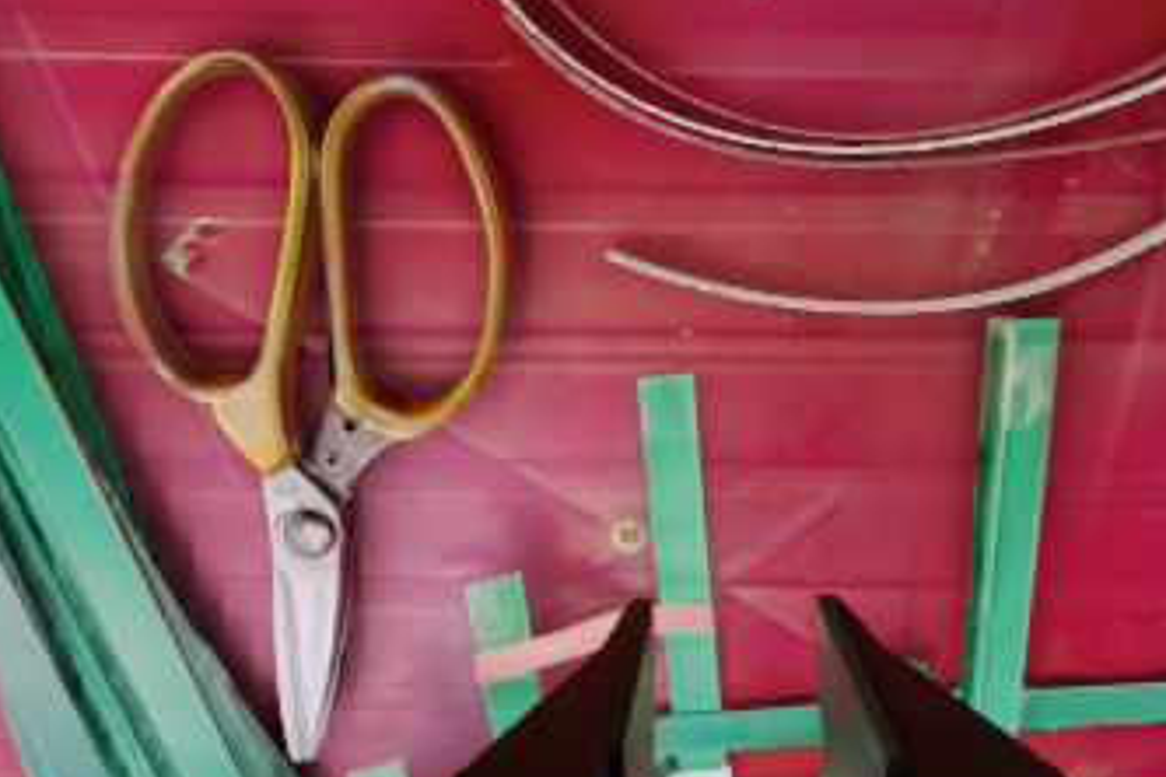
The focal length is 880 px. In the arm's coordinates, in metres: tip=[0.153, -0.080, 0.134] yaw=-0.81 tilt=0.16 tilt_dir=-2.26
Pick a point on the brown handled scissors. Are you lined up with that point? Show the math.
Brown handled scissors: pixel (316, 631)
Spot straight below the gripper: (721, 508)
Offset right in the picture ≈ -0.126 m
Offset up in the picture ≈ -0.036 m
Picture right, in the arm's axes = (cos(yaw), sin(yaw)) = (cos(-0.81), sin(-0.81)) = (0.689, -0.724)
Picture up, in the arm's axes = (-sin(yaw), cos(yaw)) = (0.724, 0.689)
Move = offset right × picture right + offset up × picture up = -0.126 × (0.689, -0.724) + (-0.036) × (0.724, 0.689) = (-0.113, 0.066) m
Target = tip + move = (0.153, -0.080) + (-0.113, 0.066) = (0.040, -0.014) m
Length of the move = √((-0.113)² + 0.066²) = 0.131 m
Lined up (within 0.02 m)? 0.131 ≥ 0.02, so no
